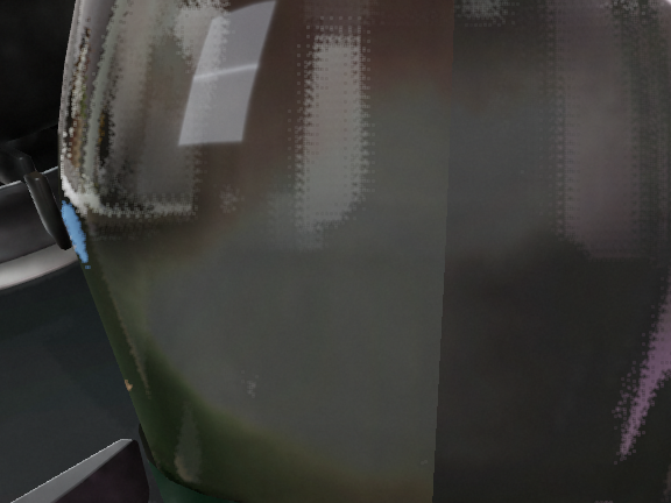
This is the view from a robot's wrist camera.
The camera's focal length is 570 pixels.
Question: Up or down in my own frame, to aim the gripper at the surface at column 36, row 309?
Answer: Down.

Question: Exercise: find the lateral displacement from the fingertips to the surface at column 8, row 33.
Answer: Left 6.7 inches.

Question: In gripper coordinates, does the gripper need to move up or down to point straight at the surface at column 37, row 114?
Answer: Up.

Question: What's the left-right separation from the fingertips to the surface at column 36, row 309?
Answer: Left 6.8 inches.

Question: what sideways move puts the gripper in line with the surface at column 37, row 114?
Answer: Left 7.1 inches.

